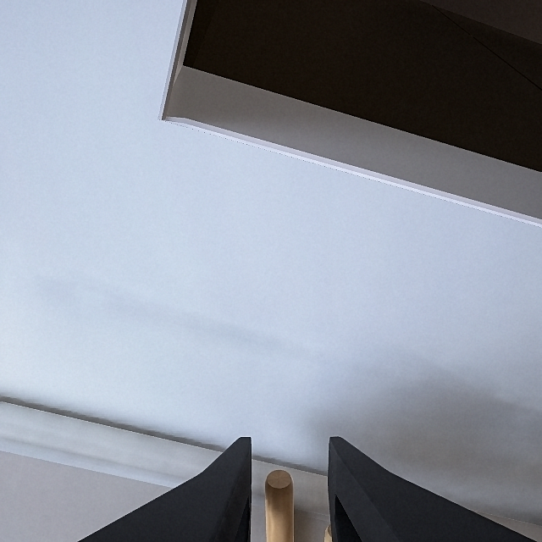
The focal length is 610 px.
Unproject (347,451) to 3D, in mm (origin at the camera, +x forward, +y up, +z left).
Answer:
(127, -38, -16)

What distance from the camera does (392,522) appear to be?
0.084m

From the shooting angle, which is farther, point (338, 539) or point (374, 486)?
point (338, 539)

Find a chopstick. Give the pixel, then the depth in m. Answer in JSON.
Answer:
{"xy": [284, 500], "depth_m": 0.145}

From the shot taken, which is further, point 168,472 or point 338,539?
point 168,472

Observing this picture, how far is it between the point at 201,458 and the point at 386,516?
0.081m

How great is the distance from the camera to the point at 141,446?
0.509 feet

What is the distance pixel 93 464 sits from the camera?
0.147 m

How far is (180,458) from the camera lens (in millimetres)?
156

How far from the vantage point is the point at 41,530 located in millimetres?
160

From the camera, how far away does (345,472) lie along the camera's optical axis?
116 millimetres

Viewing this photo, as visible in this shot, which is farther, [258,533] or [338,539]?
[258,533]

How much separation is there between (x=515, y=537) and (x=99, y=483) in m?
0.104

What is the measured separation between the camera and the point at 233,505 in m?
0.100

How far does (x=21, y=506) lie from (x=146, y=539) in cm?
9.3

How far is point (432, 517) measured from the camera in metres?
0.086

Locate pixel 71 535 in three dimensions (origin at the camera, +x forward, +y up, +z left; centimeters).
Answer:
(16.1, -7.0, 5.3)

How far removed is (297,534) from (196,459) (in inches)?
1.34
